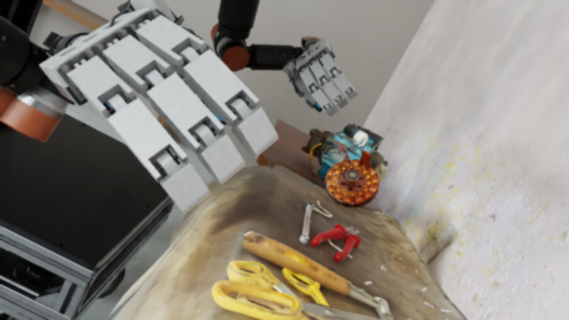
From the camera, how far is the hammer seen at [256, 244]? Write numbers in words.
six hundred twenty-four millimetres
I need the actual distance from the silver wrench seen at [305, 238] to the hammer seen at [256, 244], not the on-screen one. Write numbers in words.
one hundred fifty-four millimetres
If I'm looking through this camera, how far away is the silver wrench seen at [305, 238]? Write numbers in words.
seven hundred sixty millimetres
Not the pixel distance, the real one: how far is the copper wound motor stator seen at [337, 181] from the large yellow handled scissors seen at [266, 286]? Write numbers in words.
six hundred eleven millimetres
Estimate the distance from the camera to the copper wound motor stator seen at [337, 181]. Write numbers in words.
one thousand one hundred twenty-five millimetres
The large yellow handled scissors seen at [266, 286] — depth? Write numbers in words.
five hundred forty-one millimetres
800 millimetres: is point [156, 220] farther than that from the camera? True or false?
true
